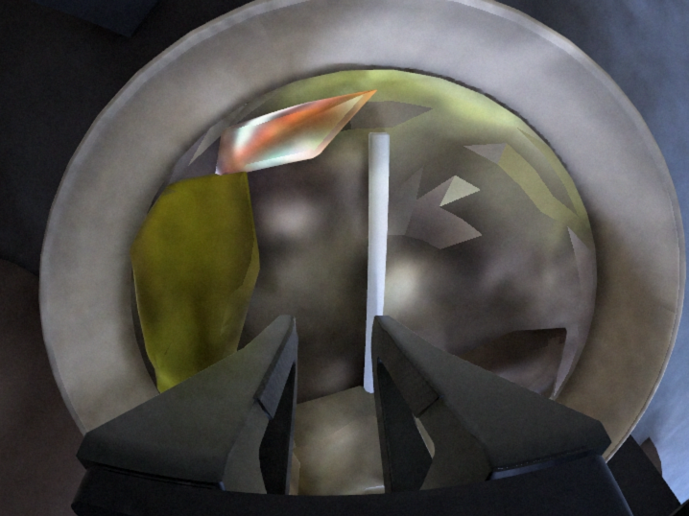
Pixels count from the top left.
Before grasping the point at (11, 383), what lateral and vertical alignment move is needed (inches)?
Shift it 7.7in to the left and 2.5in down.
Say how far the tool tip is from the point at (336, 102). Measure in inches.
It measures 2.7in.
